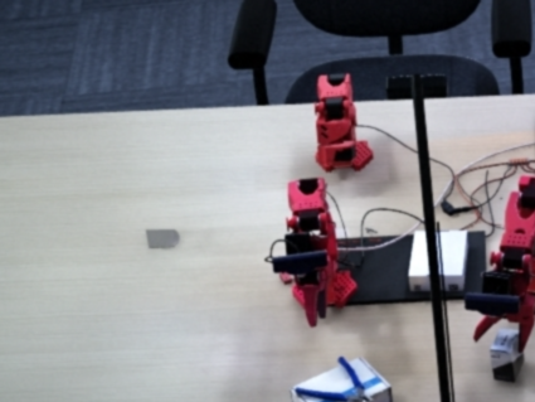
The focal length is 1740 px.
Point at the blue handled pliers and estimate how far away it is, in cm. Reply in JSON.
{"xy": [336, 398], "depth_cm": 272.5}
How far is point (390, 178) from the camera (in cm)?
329.0
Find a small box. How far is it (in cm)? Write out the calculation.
Pixel: (506, 340)
Edges: (507, 329), (507, 381)
Size in pixels = 381 - 329 = 52 px
True size ~ 8.5 cm
Depth = focal length * true size / size in pixels = 1740 * 8.5 / 52 = 284.4 cm
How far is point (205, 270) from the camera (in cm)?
309.6
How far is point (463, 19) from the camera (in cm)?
408.8
